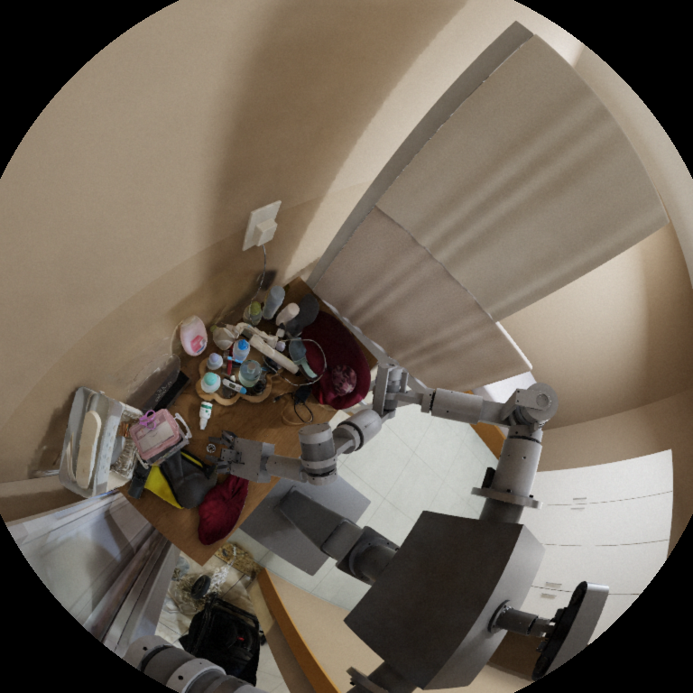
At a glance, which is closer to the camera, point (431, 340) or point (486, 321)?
point (486, 321)

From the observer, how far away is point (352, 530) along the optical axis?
0.646m

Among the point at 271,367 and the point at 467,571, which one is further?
the point at 271,367

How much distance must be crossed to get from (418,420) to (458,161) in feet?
6.899

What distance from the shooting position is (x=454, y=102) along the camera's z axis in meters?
0.322

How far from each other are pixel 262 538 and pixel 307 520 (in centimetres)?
44.2

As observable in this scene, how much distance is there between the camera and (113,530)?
437 millimetres

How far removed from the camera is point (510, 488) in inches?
15.82

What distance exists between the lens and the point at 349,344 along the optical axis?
89.2 cm

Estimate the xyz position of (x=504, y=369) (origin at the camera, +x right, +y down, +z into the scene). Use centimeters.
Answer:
(51.6, 7.5, 75.6)

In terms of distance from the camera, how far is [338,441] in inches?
19.80

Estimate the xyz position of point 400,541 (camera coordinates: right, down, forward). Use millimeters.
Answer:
(440, 1602, 1735)

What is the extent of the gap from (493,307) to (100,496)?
1.140 metres

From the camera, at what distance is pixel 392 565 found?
1.376 feet

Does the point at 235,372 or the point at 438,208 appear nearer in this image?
the point at 438,208

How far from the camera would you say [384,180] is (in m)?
0.530

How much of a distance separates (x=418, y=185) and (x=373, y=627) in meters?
0.902
